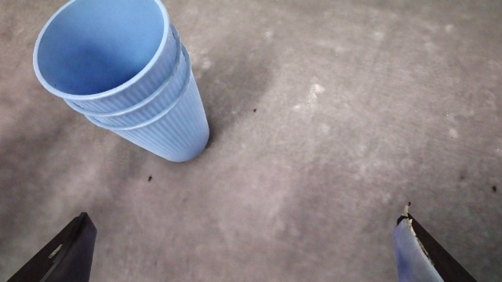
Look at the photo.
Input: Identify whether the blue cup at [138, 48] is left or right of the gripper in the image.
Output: Left.
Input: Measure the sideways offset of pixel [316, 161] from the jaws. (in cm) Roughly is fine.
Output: Right: 6 cm.
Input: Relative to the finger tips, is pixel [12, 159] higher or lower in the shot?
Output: Higher.
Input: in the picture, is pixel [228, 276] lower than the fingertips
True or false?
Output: True.
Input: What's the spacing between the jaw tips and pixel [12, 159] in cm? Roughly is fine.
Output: 34 cm.
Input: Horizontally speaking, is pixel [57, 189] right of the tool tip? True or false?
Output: False.
